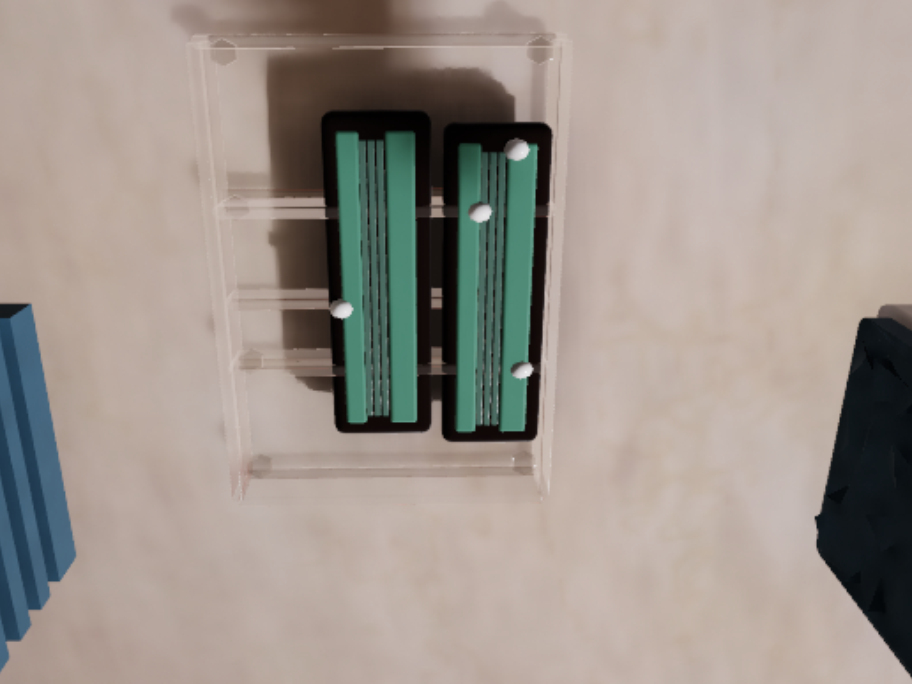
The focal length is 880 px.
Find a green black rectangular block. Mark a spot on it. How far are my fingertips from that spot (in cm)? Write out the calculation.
Where the fingertips would meet: at (438, 437), depth: about 7.6 cm
Green black rectangular block: at (483, 310), depth: about 10.7 cm
Forward = object depth - fingertip depth = 10.7 - 7.6 = 3.1 cm
Right of the fingertips: about 0.6 cm
Down from the fingertips: about -1.4 cm
Straight-line distance = sqrt(forward^2 + right^2 + down^2) = sqrt(3.1^2 + 0.6^2 + (-1.4)^2) = 3.5 cm
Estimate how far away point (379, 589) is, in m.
0.132
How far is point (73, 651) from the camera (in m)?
0.135
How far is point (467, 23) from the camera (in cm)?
10.2
